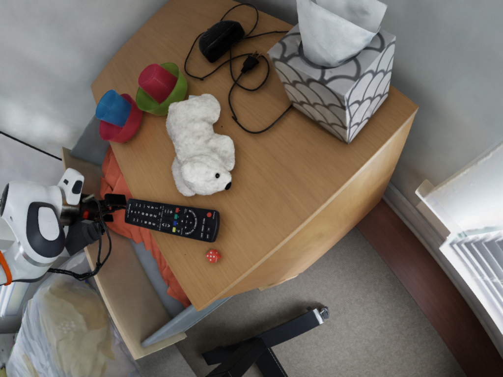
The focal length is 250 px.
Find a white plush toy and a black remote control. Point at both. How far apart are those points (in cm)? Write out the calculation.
White plush toy: at (195, 155), depth: about 35.6 cm
Black remote control: at (192, 228), depth: about 37.5 cm
Difference across the image: about 11.0 cm
Depth difference = 37.5 - 35.6 = 1.9 cm
Total distance = sqrt(difference across the image^2 + depth difference^2) = sqrt(11.0^2 + 1.9^2) = 11.2 cm
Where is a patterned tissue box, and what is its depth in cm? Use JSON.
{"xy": [347, 76], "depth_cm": 22.2}
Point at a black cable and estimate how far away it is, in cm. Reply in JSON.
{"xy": [249, 62], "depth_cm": 41.9}
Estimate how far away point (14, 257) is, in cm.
32.2
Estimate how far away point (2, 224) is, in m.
0.838
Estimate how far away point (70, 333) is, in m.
0.688
